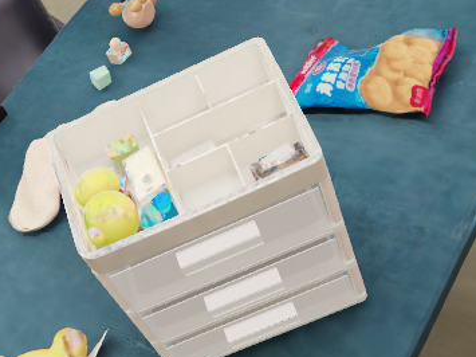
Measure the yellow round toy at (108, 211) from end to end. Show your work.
Physical size: about 6.5 cm
Edges: (94, 167), (118, 241)
Size in pixels = sqrt((118 - 94)^2 + (241 - 167)^2) = 78 px
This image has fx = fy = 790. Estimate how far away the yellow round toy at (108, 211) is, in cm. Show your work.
Depth = focal length * physical size / size in pixels = 790 * 6.5 / 78 = 65.8 cm
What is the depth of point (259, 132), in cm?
63.0
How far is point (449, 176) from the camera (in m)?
0.82
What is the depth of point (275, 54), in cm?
102.4
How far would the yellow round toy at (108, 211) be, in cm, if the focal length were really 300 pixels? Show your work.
Depth = focal length * physical size / size in pixels = 300 * 6.5 / 78 = 25.0 cm
